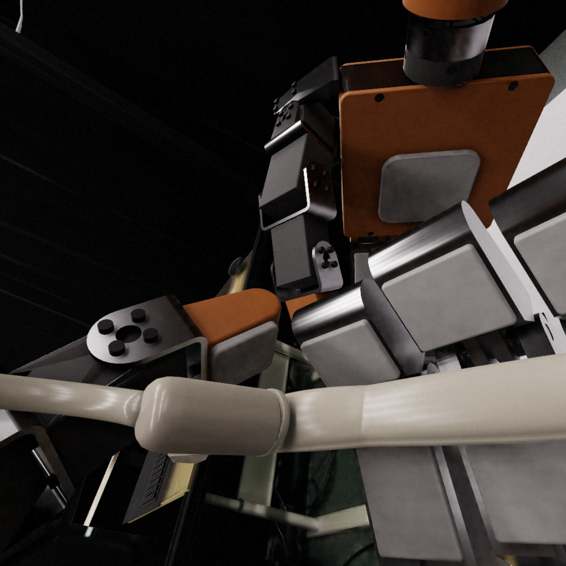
Taking the point at 16,498 as the reference, the point at 199,57 is farther away by 132 centimetres.
Taking the point at 530,271 as the reference, the point at 335,279 is farther away by 13 centimetres.
Looking through the camera, the point at 184,340 is about 10 centimetres away.
Seen from the camera, the point at 389,268 lies at a depth of 10 centimetres.
